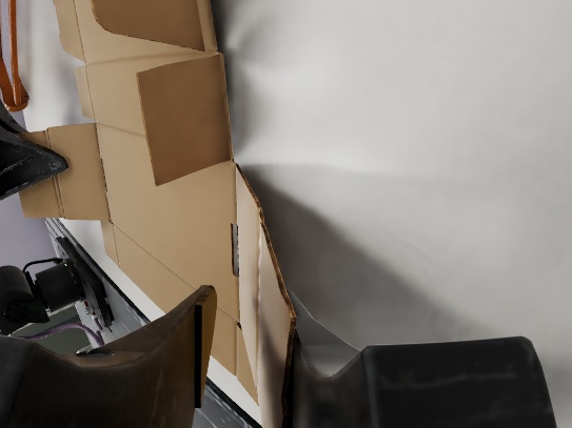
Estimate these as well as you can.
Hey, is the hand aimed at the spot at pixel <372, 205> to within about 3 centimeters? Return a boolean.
false
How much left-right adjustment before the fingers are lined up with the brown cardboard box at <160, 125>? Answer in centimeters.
left 3.3 centimeters
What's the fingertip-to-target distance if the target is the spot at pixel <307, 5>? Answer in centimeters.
about 10.2 centimeters
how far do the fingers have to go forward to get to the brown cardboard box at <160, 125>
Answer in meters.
about 0.038 meters
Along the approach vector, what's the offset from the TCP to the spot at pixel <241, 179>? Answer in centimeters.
about 3.6 centimeters
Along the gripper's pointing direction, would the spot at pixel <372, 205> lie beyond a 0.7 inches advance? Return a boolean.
false
